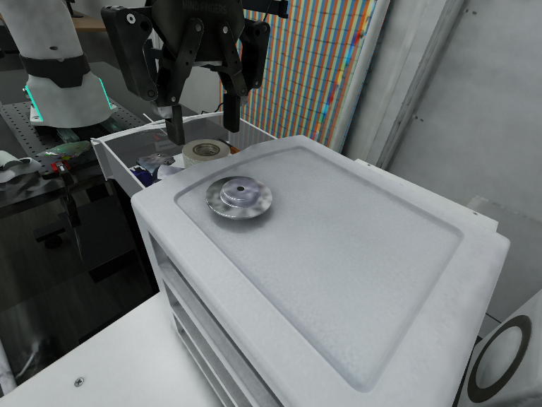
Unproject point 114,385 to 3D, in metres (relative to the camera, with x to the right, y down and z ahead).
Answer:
(-0.142, 0.165, 0.231)

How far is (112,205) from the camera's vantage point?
132.6 centimetres

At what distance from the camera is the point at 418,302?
132 mm

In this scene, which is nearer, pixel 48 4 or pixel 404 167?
pixel 48 4

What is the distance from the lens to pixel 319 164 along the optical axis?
0.230 meters

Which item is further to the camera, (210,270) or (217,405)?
(217,405)

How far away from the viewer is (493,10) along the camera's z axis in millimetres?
804

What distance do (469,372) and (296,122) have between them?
130.5 centimetres

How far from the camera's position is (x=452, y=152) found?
3.403 ft

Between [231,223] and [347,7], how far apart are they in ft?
3.732

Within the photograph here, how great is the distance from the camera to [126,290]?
3.879 ft

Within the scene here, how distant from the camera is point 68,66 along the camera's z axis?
1.769 ft

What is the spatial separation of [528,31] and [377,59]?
0.426m

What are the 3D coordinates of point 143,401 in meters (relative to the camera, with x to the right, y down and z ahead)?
(-0.112, 0.175, 0.224)

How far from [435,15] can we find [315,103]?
1.708ft

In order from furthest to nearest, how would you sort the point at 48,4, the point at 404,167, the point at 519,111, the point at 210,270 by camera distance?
the point at 404,167
the point at 519,111
the point at 48,4
the point at 210,270

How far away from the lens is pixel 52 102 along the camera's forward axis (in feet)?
1.844
